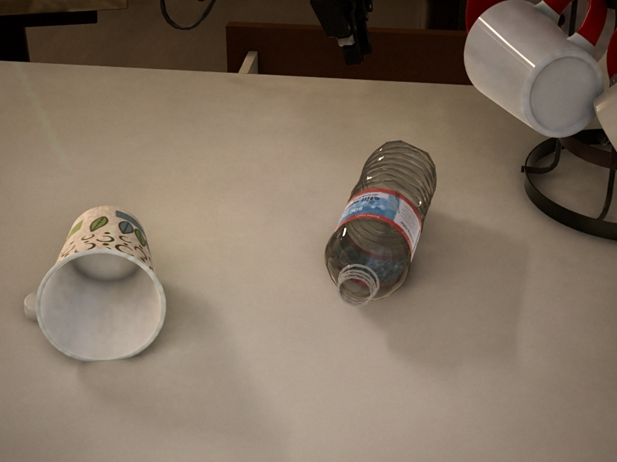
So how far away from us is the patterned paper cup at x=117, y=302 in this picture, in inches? 32.1 inches
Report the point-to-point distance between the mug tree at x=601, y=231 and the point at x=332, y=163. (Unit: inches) 10.2 inches
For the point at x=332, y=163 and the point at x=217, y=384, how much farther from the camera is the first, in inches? 11.2 inches
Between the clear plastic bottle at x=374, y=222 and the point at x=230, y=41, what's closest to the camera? The clear plastic bottle at x=374, y=222
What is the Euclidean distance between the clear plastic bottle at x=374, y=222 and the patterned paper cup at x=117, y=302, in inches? 8.0 inches
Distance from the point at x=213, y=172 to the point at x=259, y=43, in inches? 19.5 inches
